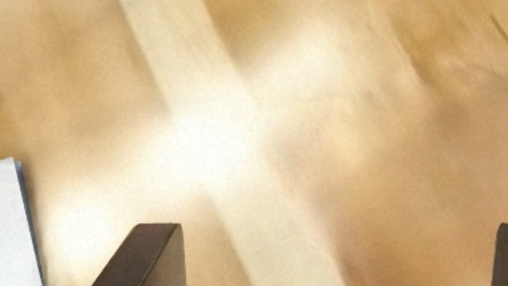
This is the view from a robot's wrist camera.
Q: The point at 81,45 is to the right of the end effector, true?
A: no
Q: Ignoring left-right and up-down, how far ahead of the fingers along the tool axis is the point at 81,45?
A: 0.132 meters
